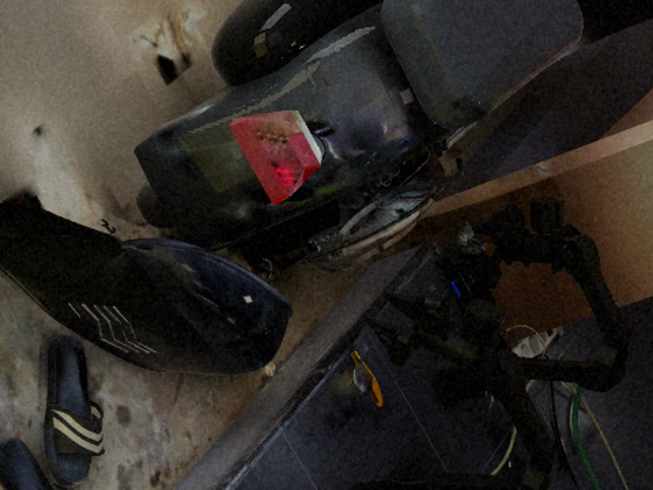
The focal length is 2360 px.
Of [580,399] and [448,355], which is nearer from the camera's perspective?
[448,355]

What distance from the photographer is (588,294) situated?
15.258 ft

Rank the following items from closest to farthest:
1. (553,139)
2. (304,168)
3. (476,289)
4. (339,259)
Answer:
(304,168) → (339,259) → (476,289) → (553,139)

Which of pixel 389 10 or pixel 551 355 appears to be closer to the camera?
pixel 389 10

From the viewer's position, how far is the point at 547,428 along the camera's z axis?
518.1 cm

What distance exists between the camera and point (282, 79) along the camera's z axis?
418.0 centimetres

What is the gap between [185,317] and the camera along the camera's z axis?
417.3 cm

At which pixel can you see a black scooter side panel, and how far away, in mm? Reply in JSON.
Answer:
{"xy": [234, 316], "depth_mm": 4185}

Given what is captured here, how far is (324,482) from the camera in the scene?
447.9 cm

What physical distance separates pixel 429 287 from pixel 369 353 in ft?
1.002

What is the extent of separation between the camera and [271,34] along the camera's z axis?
4.169 m

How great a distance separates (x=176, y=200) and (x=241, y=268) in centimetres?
16.9

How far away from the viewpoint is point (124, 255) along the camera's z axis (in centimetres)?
411.1

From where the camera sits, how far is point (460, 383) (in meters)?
4.840

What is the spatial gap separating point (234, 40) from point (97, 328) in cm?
57.7

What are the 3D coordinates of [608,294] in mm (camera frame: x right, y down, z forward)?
(555, 98, 4657)

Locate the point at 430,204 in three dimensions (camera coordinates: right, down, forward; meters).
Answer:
(0.196, -0.076, 4.459)

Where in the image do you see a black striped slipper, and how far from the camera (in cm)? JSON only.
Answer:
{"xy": [68, 445], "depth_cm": 411.9}

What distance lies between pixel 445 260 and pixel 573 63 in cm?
110.1
